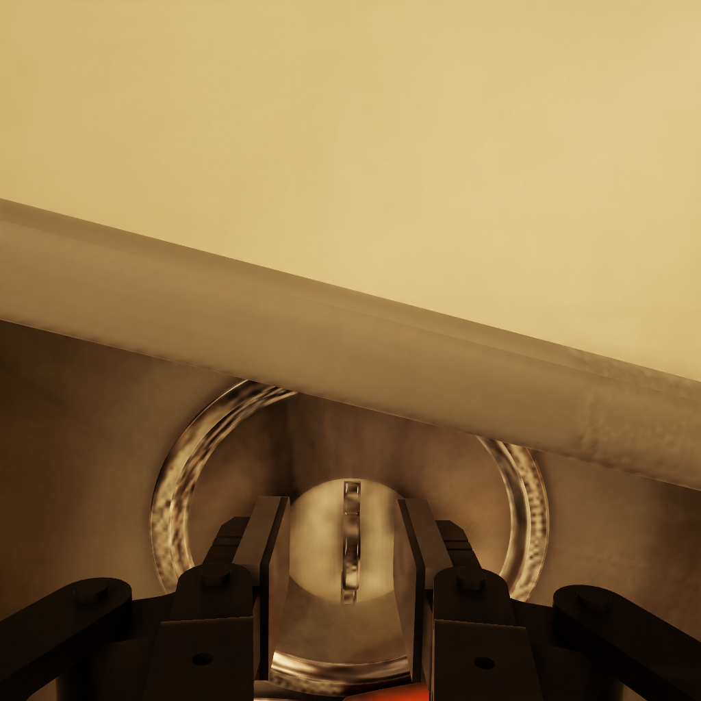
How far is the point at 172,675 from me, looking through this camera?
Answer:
7.8 centimeters
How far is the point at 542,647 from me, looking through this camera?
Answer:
10.3 centimeters
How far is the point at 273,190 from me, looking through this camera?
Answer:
7.9 centimeters
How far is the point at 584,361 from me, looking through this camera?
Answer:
8.4 centimeters
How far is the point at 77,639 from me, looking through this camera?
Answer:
9.5 centimeters
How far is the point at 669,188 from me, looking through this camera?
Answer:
8.0 centimeters
